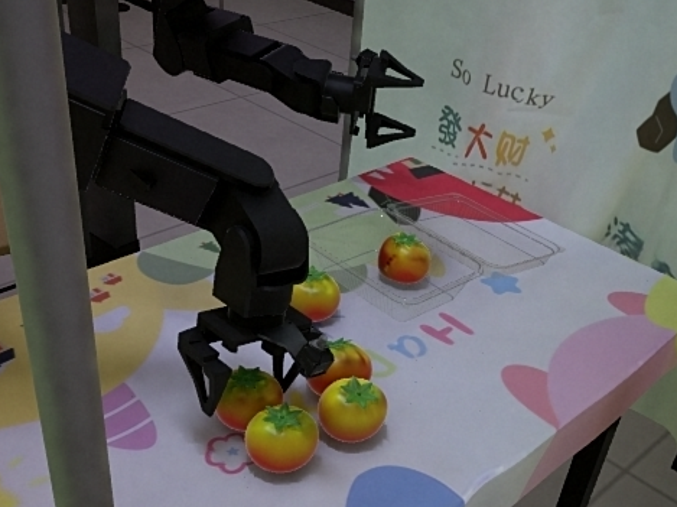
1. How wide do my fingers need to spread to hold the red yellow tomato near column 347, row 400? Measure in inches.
2.8 inches.
